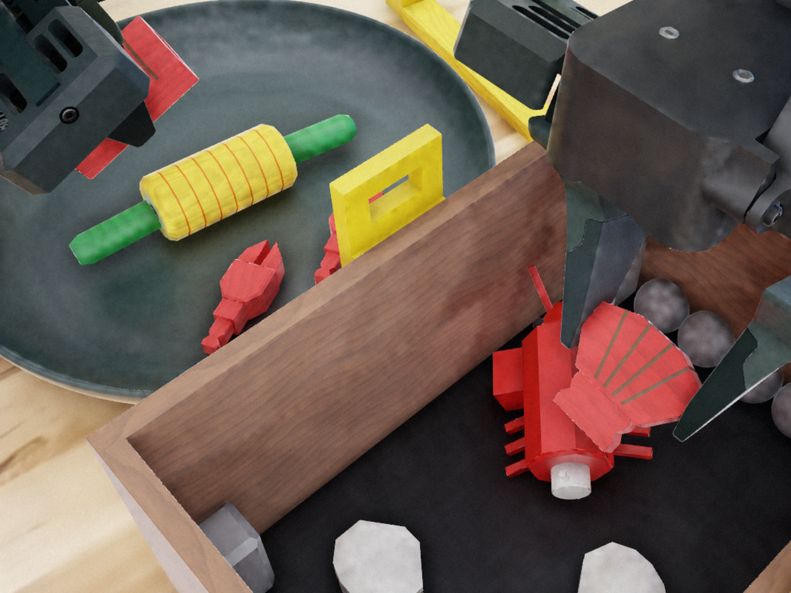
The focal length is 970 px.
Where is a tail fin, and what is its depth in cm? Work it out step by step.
Pixel: (640, 378)
Edges: (579, 427), (664, 334)
Apparent span = √((664 - 579)² + (427 - 334)²) = 126 px
Actual span ≈ 4.0 cm
Depth = focal length · actual span / apparent span = 970 · 4.0 / 126 = 30.8 cm
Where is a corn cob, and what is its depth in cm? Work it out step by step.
Pixel: (204, 196)
Edges: (155, 210), (289, 146)
Apparent span = √((289 - 155)² + (210 - 146)²) = 148 px
Actual span ≈ 6.6 cm
Depth = focal length · actual span / apparent span = 970 · 6.6 / 148 = 43.3 cm
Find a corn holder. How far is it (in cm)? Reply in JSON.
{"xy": [145, 219], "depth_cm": 42.9}
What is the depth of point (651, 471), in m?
0.376
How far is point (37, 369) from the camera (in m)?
0.366
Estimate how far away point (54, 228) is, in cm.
45.2
